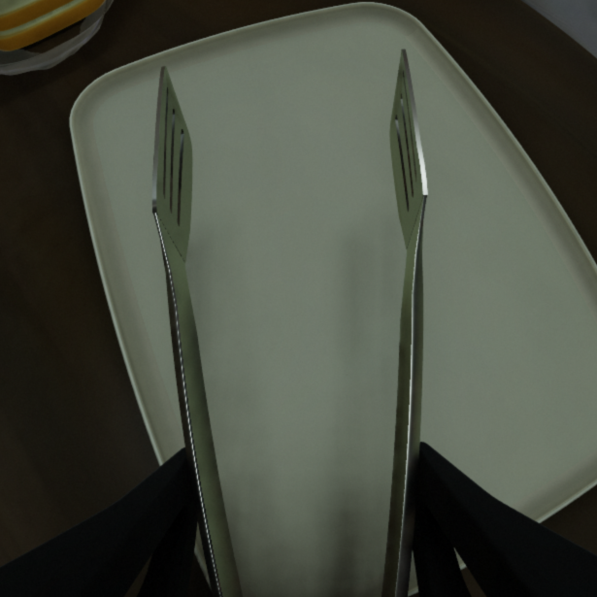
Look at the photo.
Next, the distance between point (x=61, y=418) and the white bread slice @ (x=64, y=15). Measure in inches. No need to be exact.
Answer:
11 inches.
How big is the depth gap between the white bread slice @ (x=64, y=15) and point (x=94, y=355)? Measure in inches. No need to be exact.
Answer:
3 inches.
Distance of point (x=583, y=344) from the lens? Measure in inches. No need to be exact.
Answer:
8 inches.
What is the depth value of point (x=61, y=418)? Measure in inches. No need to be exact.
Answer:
7 inches.
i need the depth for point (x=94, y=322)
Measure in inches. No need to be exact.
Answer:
8 inches.
